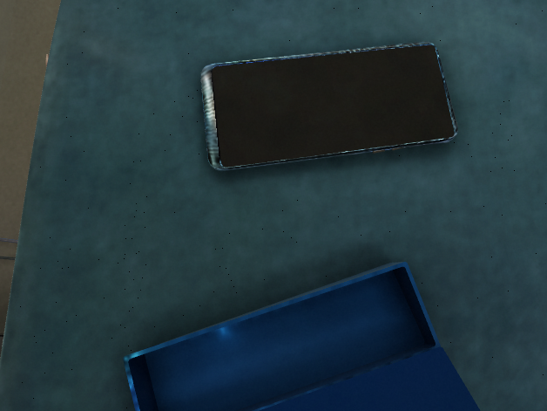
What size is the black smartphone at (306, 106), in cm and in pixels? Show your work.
Actual size ≈ 16.6 cm
Edge pixels: (204, 119), (448, 90)
Size in pixels = sqrt((448 - 204)^2 + (119 - 90)^2) = 246 px
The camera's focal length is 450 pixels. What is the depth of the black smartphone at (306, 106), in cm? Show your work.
Distance from the camera = focal length * actual size / size in pixels = 450 * 16.6 / 246 = 30.4 cm
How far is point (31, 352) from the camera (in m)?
0.259
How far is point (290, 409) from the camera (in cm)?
23.1
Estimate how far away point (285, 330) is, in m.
0.275
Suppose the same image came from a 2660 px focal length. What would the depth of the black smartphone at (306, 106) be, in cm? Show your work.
Distance from the camera = focal length * actual size / size in pixels = 2660 * 16.6 / 246 = 179.5 cm
